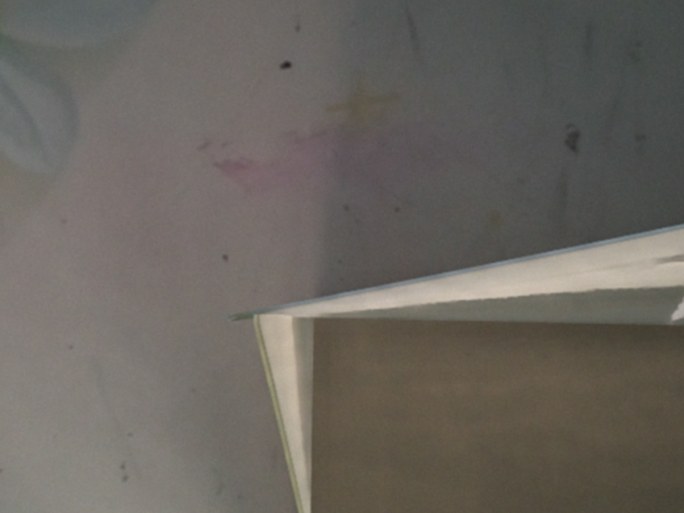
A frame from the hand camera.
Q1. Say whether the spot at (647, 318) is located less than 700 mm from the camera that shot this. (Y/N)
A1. Y.

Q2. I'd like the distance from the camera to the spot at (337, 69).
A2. Roughly 339 mm.

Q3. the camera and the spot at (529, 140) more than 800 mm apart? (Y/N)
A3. N.

